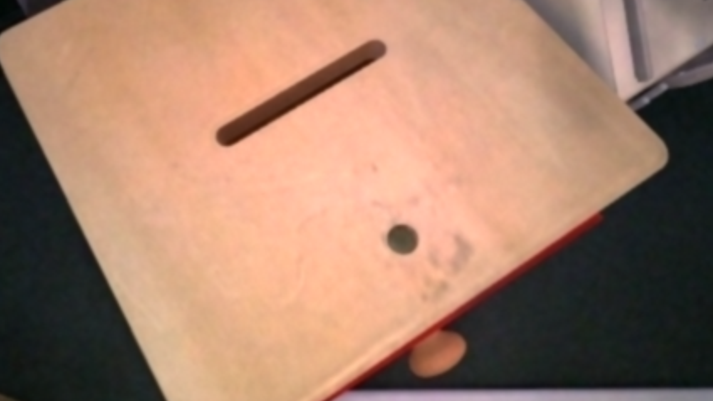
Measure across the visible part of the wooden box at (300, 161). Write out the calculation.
Real span ≈ 15.0 cm
Edge pixels: (98, 261), (557, 35)
Apparent span = sqrt((557 - 98)^2 + (261 - 35)^2) = 512 px
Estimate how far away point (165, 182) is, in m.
0.094
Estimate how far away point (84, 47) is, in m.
0.106
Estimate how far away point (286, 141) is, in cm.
9.6
